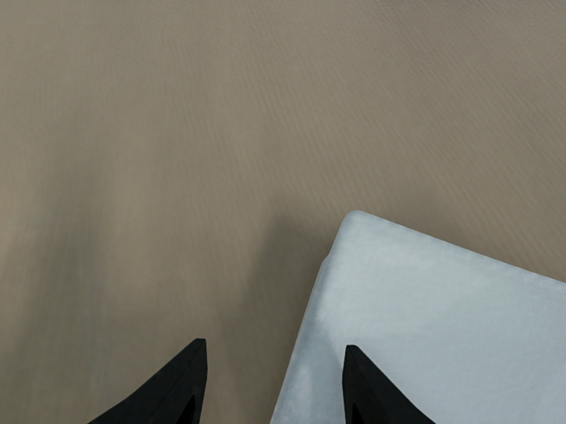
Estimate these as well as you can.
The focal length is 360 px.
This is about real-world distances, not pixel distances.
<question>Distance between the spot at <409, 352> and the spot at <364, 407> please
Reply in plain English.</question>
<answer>Straight-line distance, the spot at <409, 352> to the spot at <364, 407>: 4.0 centimetres.</answer>
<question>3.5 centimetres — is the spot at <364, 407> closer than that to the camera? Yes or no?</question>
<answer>no</answer>
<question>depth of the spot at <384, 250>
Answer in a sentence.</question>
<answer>In camera coordinates, the spot at <384, 250> has a depth of 12.7 centimetres.</answer>
